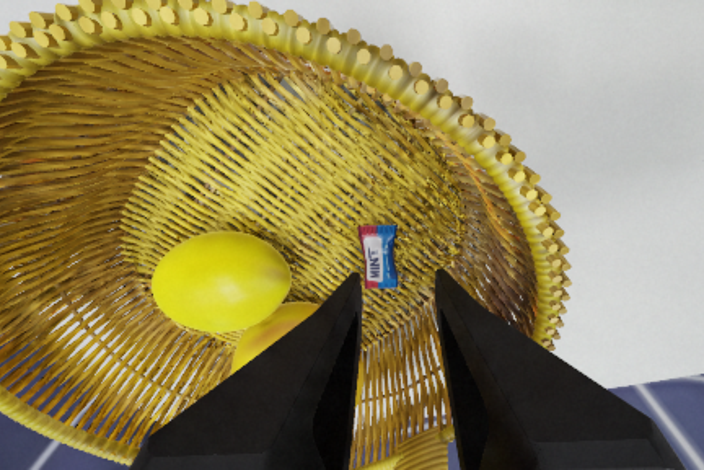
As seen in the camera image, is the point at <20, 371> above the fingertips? no
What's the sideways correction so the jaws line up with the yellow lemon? left by 8.3 centimeters
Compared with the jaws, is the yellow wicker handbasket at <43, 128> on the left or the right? left
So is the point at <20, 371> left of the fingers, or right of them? left
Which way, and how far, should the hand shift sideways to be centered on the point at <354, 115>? left by 2.1 centimeters
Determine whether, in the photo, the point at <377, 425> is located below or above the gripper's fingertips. below
